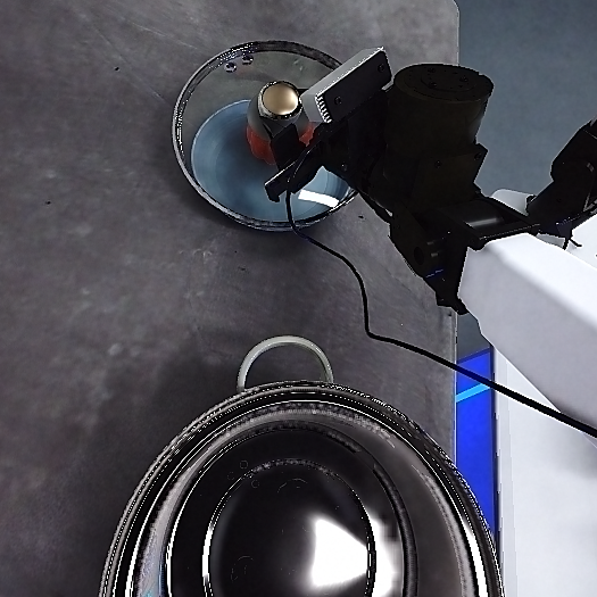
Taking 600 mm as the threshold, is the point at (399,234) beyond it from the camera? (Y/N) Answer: N
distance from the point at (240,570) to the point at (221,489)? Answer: 57 mm
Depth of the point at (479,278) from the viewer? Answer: 250 mm
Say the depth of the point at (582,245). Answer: 529 mm
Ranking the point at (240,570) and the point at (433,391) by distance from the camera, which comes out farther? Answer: the point at (433,391)
